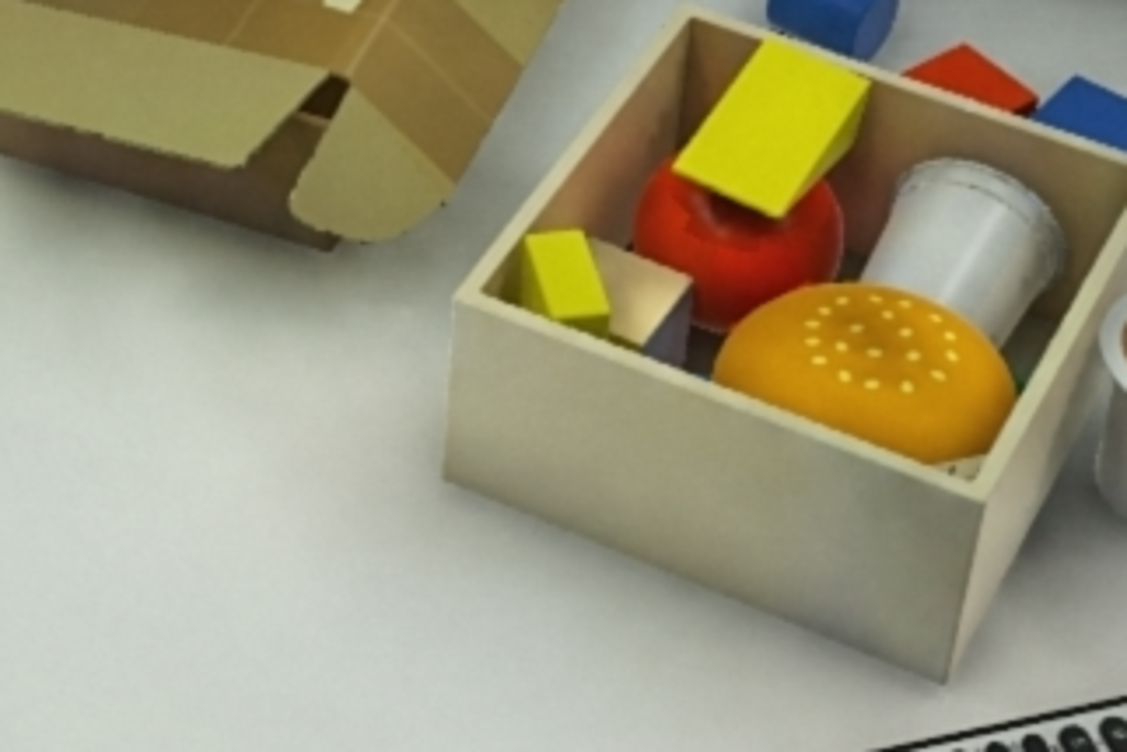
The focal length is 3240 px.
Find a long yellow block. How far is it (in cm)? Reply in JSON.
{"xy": [764, 159], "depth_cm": 79.8}
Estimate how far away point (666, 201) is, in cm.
81.6
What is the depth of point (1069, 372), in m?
0.760
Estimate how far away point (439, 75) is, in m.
0.853
